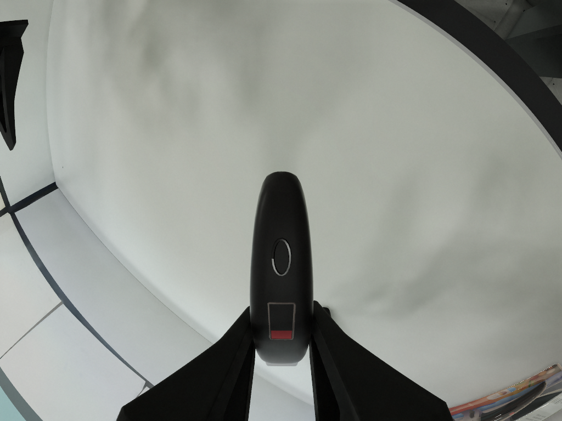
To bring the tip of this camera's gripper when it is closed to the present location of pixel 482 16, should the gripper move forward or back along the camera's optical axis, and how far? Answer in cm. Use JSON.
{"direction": "forward", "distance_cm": 22.6}

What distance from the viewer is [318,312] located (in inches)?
3.60

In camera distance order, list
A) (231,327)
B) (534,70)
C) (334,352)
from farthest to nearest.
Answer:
1. (534,70)
2. (231,327)
3. (334,352)

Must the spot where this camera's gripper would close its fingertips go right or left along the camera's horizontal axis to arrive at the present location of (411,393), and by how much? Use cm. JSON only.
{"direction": "right", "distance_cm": 2.7}

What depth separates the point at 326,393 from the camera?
7.8cm

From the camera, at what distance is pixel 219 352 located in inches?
2.61

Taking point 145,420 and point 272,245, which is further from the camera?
point 272,245

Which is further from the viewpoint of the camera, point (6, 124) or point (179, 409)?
point (6, 124)

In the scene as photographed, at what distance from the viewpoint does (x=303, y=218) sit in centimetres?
6.4

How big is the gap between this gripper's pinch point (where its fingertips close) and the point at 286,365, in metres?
0.06

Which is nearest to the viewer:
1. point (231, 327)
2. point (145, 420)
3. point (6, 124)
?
point (145, 420)

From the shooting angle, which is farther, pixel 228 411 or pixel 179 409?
pixel 228 411

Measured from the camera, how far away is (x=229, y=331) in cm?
8.0

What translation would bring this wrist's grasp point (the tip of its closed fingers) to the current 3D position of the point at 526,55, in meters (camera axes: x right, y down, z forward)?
(0.521, -0.375, 0.187)

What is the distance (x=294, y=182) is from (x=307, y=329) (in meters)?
0.06

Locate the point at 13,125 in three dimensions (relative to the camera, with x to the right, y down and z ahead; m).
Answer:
(-0.202, -0.064, 0.112)

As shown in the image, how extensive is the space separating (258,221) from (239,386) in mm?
68

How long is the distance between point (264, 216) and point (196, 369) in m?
0.04

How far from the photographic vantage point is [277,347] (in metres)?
0.10

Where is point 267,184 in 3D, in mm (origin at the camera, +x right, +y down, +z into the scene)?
(-3, -6, 63)

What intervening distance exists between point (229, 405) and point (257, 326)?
35 mm

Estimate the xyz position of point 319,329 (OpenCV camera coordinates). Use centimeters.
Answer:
(1.3, 4.0, 7.9)

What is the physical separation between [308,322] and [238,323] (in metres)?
0.03

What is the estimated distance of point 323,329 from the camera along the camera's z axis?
0.08 m

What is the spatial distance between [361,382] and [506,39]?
703 millimetres

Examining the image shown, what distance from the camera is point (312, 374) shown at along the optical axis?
0.09m

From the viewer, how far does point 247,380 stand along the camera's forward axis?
8.5 centimetres
